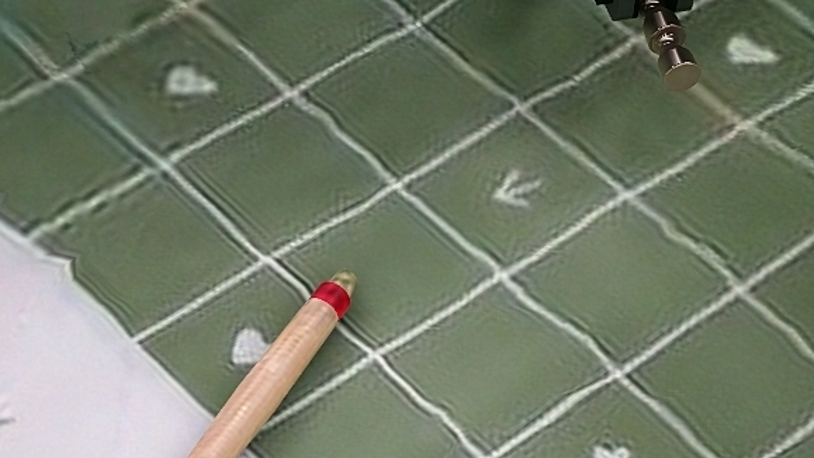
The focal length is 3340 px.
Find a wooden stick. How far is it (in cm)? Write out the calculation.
Position in the image: (272, 384)
Opposite edges: (246, 377), (280, 403)
Size in pixels = √((280 − 246)² + (403 − 377)²) = 43 px
Physical size ≈ 1.2 cm
Distance = focal length × physical size / size in pixels = 3340 × 1.2 / 43 = 93.2 cm
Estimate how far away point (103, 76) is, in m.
1.02
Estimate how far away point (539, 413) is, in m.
0.93
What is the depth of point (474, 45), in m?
1.03
